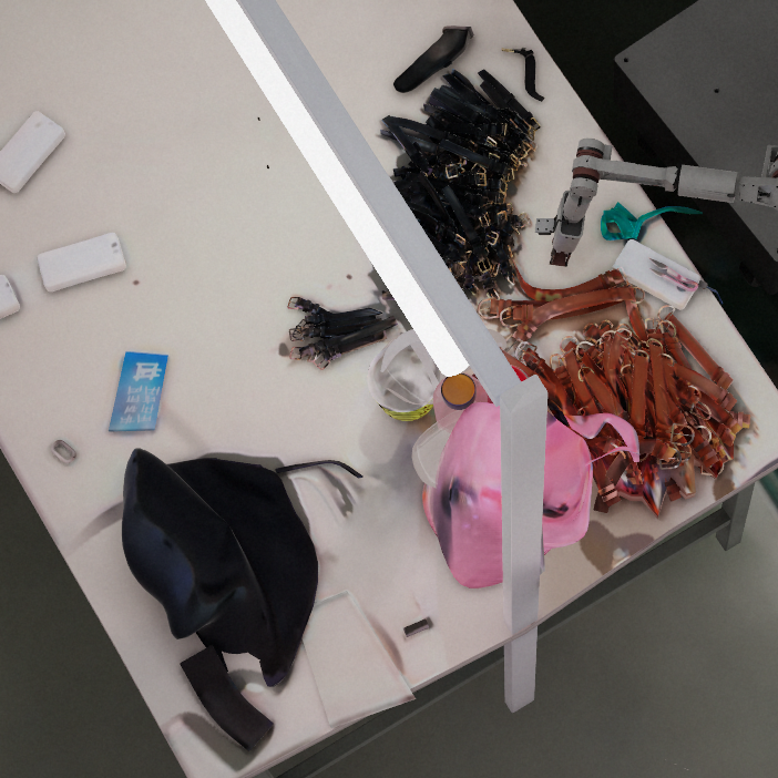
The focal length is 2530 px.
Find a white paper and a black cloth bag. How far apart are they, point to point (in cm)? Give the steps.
White paper: pixel (339, 663), depth ≈ 441.9 cm
Black cloth bag: pixel (217, 545), depth ≈ 438.4 cm
Offset across the image ≈ 29.4 cm
Depth offset = 441.9 - 438.4 = 3.5 cm
Distance = sqrt(offset across the image^2 + depth offset^2) = sqrt(29.4^2 + 3.5^2) = 29.6 cm
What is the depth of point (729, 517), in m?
5.028
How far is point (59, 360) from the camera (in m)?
4.589
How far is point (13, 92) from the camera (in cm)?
474.2
